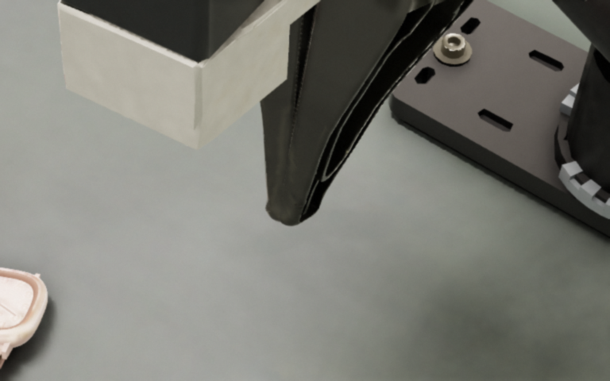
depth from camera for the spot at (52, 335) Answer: 506 mm.
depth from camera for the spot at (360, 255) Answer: 533 mm.
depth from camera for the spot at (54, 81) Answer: 579 mm.
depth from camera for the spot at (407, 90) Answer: 563 mm.
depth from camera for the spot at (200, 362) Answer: 502 mm.
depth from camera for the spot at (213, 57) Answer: 225 mm.
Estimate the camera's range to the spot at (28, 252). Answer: 527 mm.
